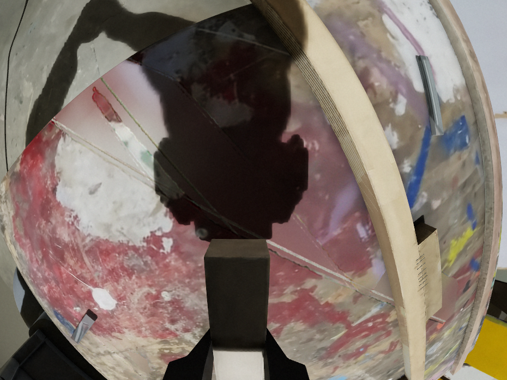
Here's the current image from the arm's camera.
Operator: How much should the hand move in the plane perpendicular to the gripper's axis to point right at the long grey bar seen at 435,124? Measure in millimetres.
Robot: You'd go 158 mm to the right and 117 mm up.
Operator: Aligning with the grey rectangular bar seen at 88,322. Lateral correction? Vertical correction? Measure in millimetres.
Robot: 143 mm to the left and 60 mm down.
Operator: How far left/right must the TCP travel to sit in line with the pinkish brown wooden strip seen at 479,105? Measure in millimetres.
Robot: Close to 236 mm to the right.
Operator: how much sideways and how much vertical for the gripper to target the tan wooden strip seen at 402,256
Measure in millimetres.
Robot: That's 119 mm to the right and 15 mm up.
